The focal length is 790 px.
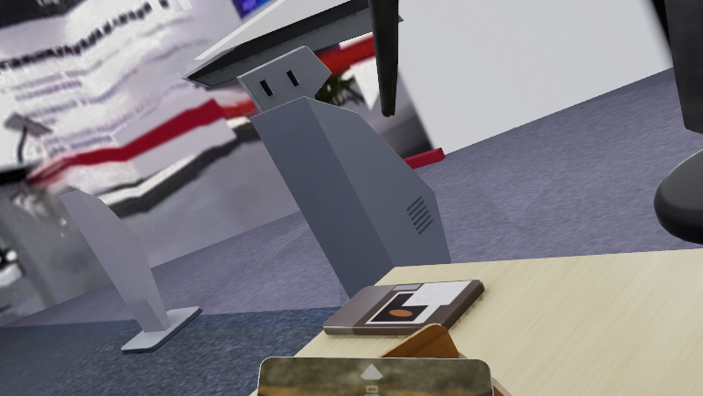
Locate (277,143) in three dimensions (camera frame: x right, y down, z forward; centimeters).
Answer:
(-16.7, -12.4, 178.6)

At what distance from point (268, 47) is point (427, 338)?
175.4cm

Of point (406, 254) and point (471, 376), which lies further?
point (406, 254)

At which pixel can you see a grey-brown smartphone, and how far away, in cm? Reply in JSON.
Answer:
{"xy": [424, 305], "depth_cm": 68.8}

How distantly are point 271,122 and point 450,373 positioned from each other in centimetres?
160.7

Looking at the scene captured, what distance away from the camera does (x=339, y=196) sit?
1.760 meters

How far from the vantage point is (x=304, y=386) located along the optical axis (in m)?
0.180

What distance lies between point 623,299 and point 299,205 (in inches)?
52.28

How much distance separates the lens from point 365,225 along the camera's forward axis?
69.25 inches

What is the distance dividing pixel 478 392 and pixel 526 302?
46.3 cm

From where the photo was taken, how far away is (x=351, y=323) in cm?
72.8

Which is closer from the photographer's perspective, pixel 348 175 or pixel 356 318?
pixel 356 318

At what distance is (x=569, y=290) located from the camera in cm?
61.3

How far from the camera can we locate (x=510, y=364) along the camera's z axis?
1.820 ft

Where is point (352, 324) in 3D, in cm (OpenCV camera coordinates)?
(0.1, 11.6, 72.5)

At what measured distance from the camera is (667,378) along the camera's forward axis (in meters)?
0.460

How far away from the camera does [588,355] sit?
520mm

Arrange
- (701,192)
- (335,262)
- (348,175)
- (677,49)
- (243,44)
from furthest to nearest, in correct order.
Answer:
(243,44) > (335,262) > (348,175) > (701,192) > (677,49)
